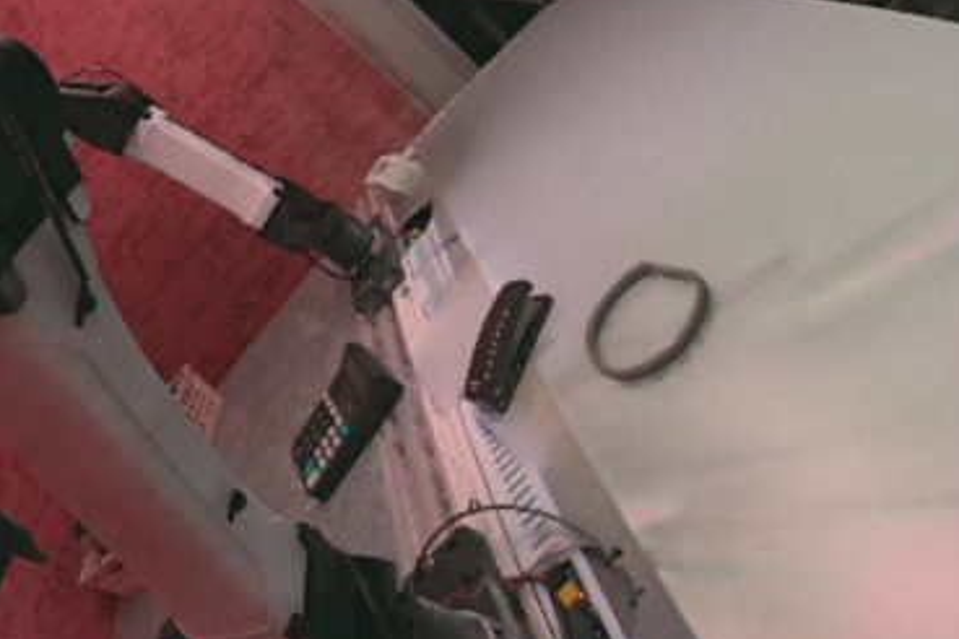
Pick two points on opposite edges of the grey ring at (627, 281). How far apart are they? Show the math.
Physical span ~ 8.9 cm
Edges: (596, 368), (693, 271)
Span in pixels = sqrt((693 - 596)**2 + (368 - 271)**2) = 137 px
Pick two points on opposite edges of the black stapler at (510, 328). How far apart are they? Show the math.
Physical span ~ 10.4 cm
Edges: (478, 407), (530, 283)
Span in pixels = sqrt((530 - 478)**2 + (407 - 283)**2) = 134 px
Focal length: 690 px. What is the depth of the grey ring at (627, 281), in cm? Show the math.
Depth = focal length * physical span / span in pixels = 690 * 8.9 / 137 = 44.8 cm
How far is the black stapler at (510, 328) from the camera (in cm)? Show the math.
Depth = focal length * physical span / span in pixels = 690 * 10.4 / 134 = 53.6 cm
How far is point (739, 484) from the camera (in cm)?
34.0
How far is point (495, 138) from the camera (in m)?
0.851
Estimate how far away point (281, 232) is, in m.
0.754
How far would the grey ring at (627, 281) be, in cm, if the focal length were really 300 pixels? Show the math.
Depth = focal length * physical span / span in pixels = 300 * 8.9 / 137 = 19.5 cm
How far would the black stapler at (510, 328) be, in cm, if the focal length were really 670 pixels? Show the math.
Depth = focal length * physical span / span in pixels = 670 * 10.4 / 134 = 52.0 cm
